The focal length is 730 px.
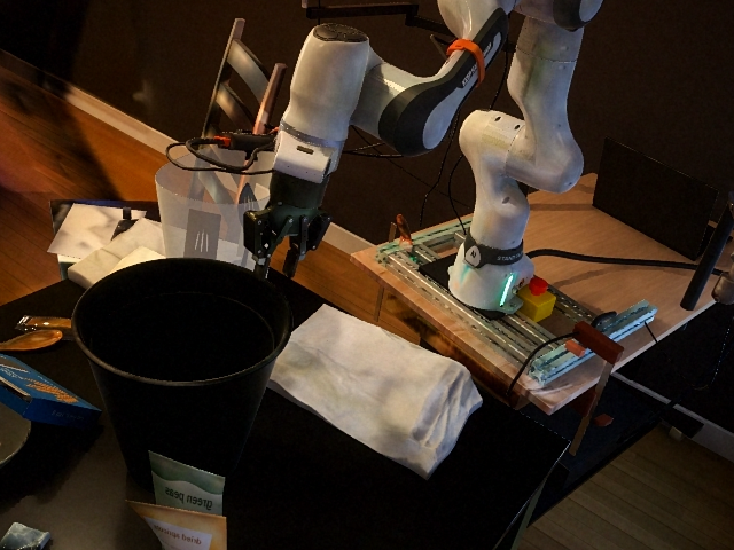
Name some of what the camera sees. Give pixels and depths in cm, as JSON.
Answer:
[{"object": "black chair", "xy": [237, 52], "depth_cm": 208.4}, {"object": "orange pouch", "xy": [180, 533], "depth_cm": 85.7}, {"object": "blue package", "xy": [40, 397], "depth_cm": 102.9}, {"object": "white cloth", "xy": [423, 399], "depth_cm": 126.0}, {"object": "black rectangular panel", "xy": [629, 188], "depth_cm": 198.9}, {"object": "black bin", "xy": [185, 344], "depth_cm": 114.9}]

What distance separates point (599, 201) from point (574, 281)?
442mm

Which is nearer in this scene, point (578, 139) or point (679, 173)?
point (679, 173)

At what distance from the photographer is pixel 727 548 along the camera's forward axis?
2.096 meters

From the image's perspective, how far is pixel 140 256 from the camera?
58.76 inches

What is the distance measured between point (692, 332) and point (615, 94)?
31.83 inches

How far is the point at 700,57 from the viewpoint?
202.7 cm

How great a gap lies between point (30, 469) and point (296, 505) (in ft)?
1.267

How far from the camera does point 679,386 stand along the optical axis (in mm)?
2438

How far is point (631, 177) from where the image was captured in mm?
1964

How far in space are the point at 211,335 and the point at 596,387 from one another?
0.778m

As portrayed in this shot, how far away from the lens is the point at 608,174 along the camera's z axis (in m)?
2.024

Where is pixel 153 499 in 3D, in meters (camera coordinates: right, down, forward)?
(-0.306, 0.322, 1.064)

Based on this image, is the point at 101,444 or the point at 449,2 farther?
the point at 101,444

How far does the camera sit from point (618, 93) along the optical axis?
7.219ft

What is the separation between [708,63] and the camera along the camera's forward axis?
2.020 m

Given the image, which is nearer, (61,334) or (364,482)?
(364,482)

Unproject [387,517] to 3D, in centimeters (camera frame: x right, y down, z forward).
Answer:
(3.0, 36.2, 109.4)
